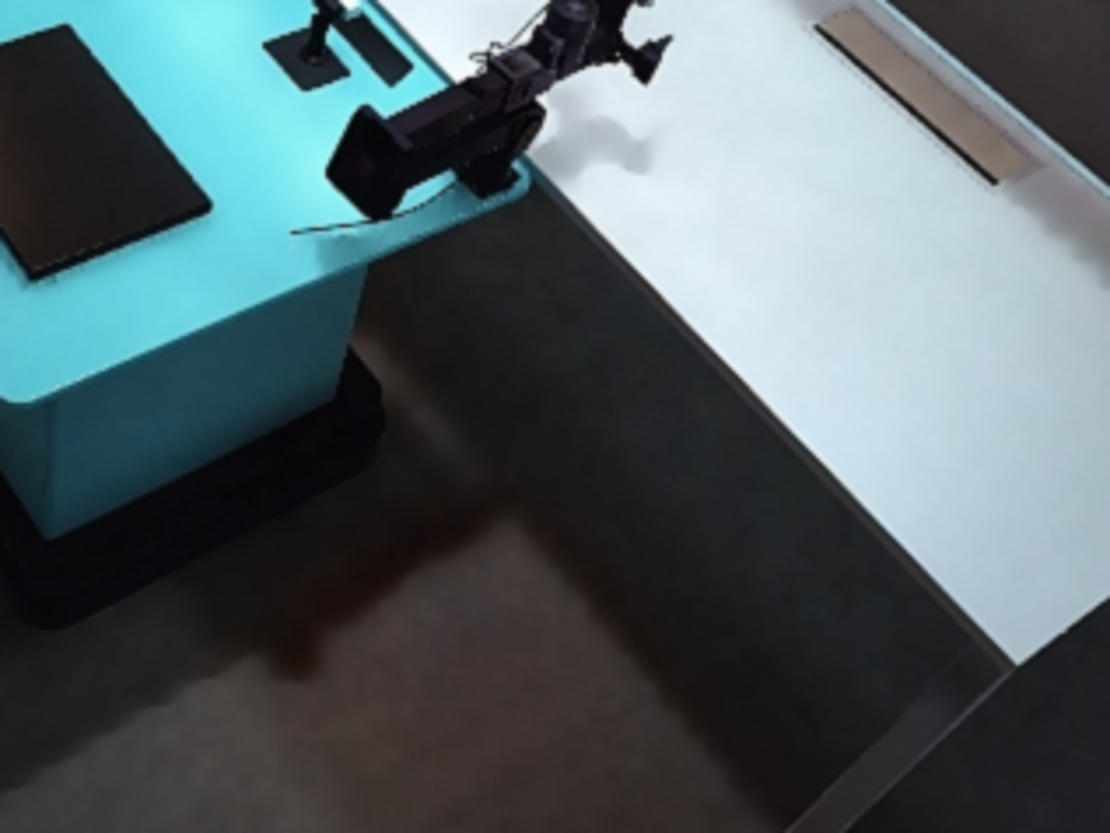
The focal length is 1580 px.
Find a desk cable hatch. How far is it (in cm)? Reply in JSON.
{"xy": [898, 64], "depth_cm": 237.1}
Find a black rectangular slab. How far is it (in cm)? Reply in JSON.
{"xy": [89, 145], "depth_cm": 203.7}
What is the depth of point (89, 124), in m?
2.060
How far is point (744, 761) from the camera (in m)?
2.490
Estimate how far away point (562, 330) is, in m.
2.969
